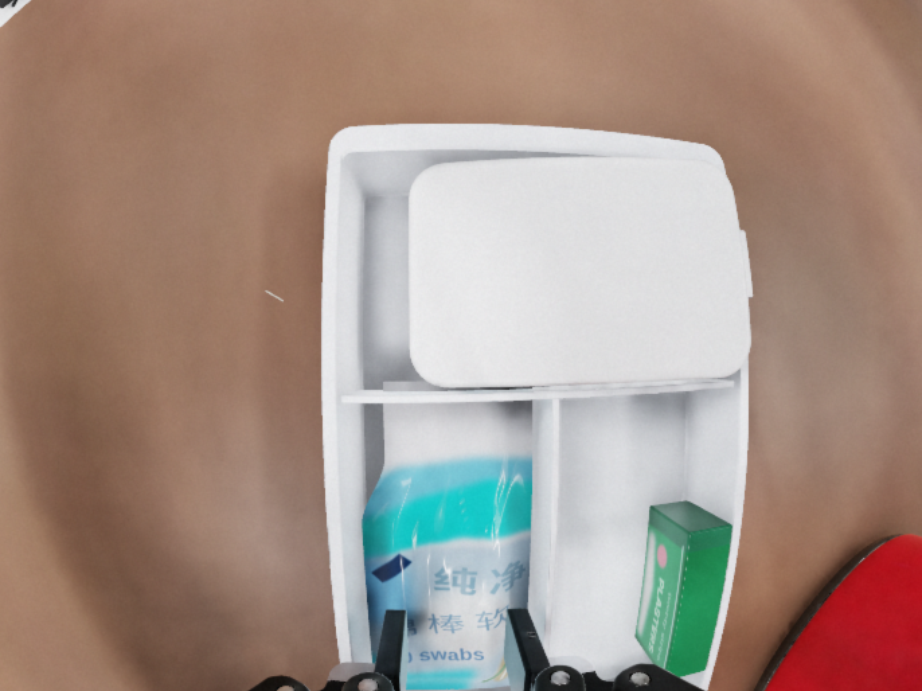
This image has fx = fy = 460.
1. Determine the left-right offset of the point at <262, 84> from the fingertips. Measure in inches. Return JSON. Count right as positive.
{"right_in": -3}
2. Across and up/down, how far is the point at <381, 43> from where the TCP is pointing in inches? Return JSON. Use signs: + is right and down.
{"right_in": -1, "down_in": -9}
